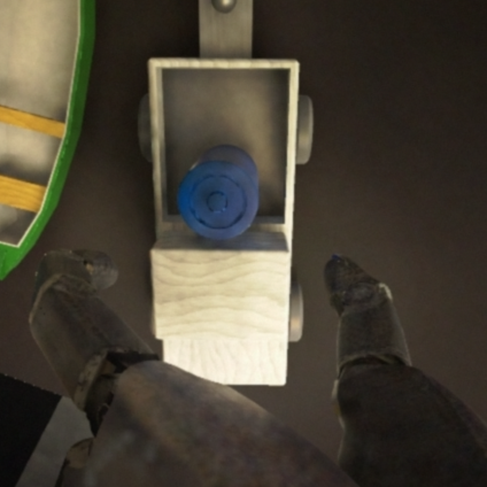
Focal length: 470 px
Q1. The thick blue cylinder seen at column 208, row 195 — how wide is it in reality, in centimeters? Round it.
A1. Around 3 centimetres.

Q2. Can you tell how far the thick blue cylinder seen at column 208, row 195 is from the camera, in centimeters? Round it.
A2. Around 19 centimetres.

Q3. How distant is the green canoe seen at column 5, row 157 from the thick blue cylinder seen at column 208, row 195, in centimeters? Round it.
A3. Around 15 centimetres.

